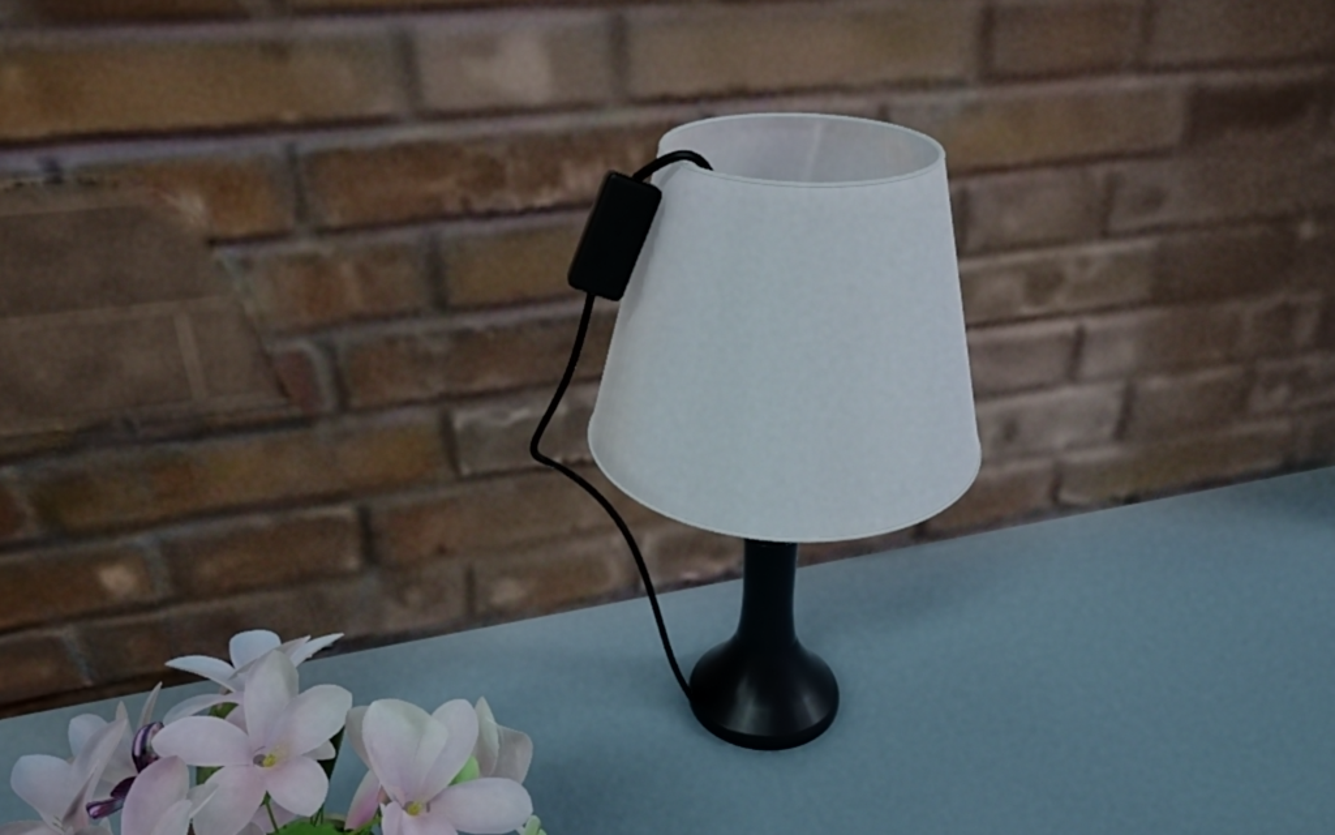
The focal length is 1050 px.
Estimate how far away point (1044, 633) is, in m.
0.743
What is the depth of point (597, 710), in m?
0.678
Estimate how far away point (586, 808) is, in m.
0.608
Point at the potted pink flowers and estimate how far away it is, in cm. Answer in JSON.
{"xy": [407, 761], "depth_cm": 39.4}
